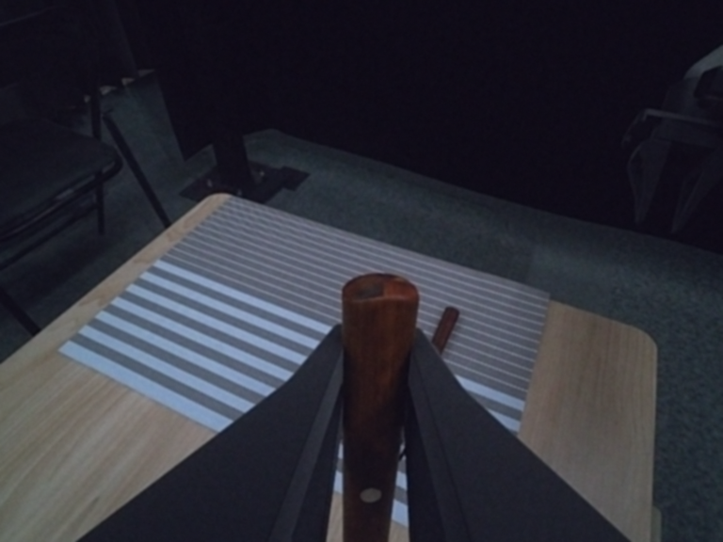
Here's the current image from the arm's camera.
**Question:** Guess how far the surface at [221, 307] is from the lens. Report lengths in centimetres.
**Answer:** 51.2 centimeters

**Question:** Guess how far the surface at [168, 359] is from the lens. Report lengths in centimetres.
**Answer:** 46.2 centimeters

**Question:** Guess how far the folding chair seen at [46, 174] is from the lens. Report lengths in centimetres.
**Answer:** 98.4 centimeters

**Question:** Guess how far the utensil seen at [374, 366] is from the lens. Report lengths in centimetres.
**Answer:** 9.9 centimeters

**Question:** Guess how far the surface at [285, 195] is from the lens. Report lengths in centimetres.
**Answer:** 167.6 centimeters

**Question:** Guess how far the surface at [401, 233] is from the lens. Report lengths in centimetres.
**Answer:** 152.6 centimeters

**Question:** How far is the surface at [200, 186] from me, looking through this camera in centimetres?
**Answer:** 169.8 centimeters

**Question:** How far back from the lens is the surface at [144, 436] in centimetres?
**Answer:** 40.7 centimeters

